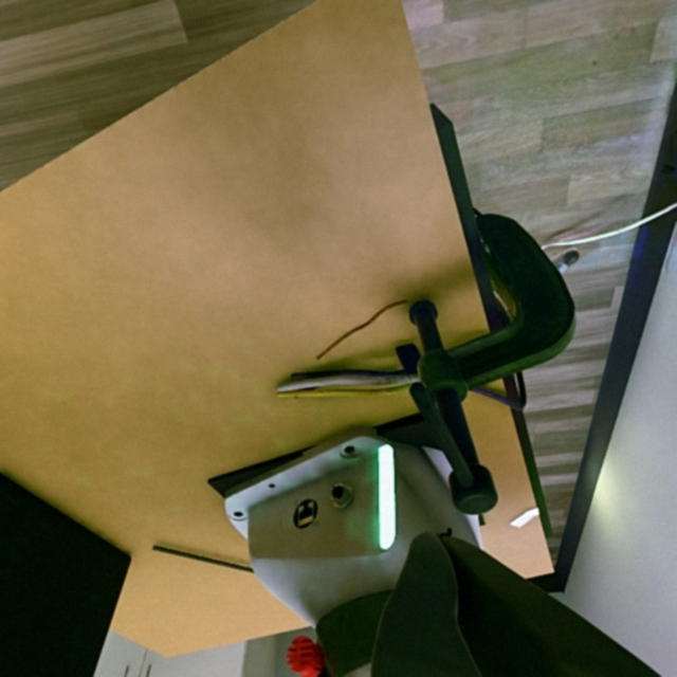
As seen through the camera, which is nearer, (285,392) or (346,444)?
(285,392)

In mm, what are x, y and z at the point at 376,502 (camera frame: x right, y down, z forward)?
(27, 118, 319)

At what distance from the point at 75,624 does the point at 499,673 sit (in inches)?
16.64

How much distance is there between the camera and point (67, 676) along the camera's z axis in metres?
0.361

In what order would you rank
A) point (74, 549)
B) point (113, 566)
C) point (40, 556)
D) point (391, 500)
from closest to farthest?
1. point (391, 500)
2. point (40, 556)
3. point (74, 549)
4. point (113, 566)

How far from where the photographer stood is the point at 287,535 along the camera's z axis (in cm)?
34.5

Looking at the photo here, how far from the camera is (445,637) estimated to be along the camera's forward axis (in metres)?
0.083

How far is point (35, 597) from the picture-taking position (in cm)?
35.8

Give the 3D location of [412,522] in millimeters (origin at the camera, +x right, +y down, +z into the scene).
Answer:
(50, 126, 305)

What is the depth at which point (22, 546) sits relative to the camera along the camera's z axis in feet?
1.188

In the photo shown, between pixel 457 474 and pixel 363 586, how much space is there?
0.170 metres

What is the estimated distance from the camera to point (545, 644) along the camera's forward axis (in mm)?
83

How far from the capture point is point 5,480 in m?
0.367

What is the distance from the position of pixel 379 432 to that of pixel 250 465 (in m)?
0.116

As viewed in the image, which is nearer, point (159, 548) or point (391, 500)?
point (391, 500)

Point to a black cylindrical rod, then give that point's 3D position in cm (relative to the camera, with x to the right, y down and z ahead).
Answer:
[465,473], at (4.8, 5.1, 16.7)

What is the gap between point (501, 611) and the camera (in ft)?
0.319
